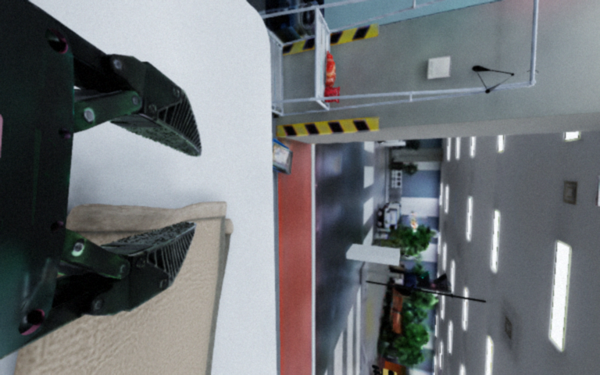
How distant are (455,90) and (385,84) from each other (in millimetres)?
497

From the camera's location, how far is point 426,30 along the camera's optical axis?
1.644 meters

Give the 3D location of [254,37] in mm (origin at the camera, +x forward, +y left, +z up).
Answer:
(347, 62, 202)

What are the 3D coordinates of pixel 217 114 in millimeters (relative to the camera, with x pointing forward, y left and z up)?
(287, 91, 81)

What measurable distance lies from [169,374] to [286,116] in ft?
6.459

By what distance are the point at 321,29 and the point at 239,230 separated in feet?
5.500

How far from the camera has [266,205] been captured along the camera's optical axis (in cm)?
38.9

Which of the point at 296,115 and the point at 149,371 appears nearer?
the point at 149,371

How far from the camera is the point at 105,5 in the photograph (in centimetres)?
18.0

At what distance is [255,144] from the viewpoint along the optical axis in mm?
358

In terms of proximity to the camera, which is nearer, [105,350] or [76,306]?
[76,306]

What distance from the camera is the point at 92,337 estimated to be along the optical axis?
0.168 m

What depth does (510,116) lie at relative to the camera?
150.3cm

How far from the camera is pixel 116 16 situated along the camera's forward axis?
0.614ft

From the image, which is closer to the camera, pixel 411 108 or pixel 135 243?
pixel 135 243

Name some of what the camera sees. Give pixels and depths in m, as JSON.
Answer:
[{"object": "rack", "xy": [277, 91], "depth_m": 1.937}]

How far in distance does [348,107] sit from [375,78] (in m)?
0.278

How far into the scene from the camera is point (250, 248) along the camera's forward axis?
352 millimetres
